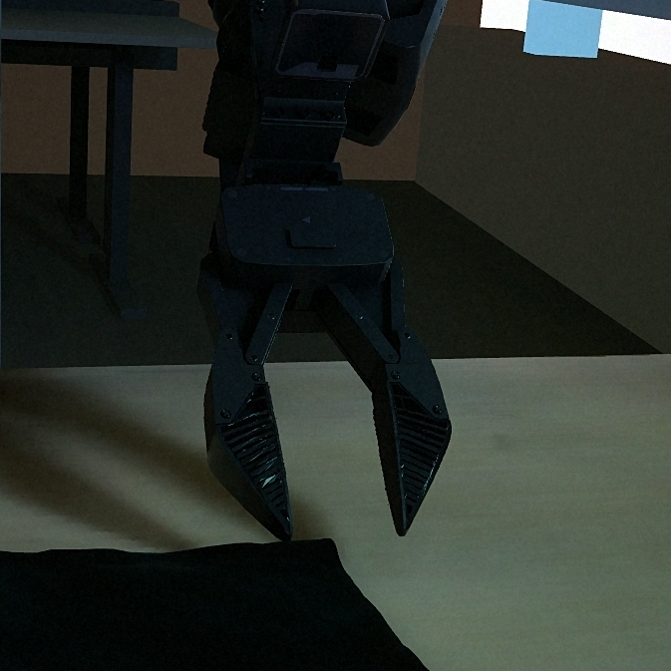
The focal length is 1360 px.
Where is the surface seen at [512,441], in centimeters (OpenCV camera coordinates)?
(10.0, 5.9, 76.4)

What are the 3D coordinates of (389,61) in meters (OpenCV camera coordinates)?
(0.029, -0.145, 0.724)

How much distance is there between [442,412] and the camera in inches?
23.76

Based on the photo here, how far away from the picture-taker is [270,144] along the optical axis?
644 mm

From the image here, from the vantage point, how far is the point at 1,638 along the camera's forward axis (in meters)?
0.500

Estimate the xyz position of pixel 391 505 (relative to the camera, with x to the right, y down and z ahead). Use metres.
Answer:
(0.024, 0.074, 0.594)

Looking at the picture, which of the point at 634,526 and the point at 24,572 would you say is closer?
the point at 24,572

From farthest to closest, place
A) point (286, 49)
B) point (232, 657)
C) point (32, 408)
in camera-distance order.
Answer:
1. point (32, 408)
2. point (286, 49)
3. point (232, 657)

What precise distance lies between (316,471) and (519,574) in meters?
0.139

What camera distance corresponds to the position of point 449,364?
0.896m

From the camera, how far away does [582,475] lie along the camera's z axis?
0.723 meters

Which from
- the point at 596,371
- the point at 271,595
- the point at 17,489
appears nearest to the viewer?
the point at 271,595

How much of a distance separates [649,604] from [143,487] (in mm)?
245

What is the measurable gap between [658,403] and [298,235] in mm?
326

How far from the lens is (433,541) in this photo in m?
0.627

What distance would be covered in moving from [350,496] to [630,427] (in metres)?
0.213

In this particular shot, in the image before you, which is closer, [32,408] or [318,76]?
[318,76]

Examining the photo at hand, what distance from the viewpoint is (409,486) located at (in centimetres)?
58.2

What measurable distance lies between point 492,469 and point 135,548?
21.3cm

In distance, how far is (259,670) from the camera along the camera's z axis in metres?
0.498

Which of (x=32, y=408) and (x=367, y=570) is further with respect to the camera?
(x=32, y=408)

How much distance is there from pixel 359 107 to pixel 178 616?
32.5 cm

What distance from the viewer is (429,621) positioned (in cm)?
55.3
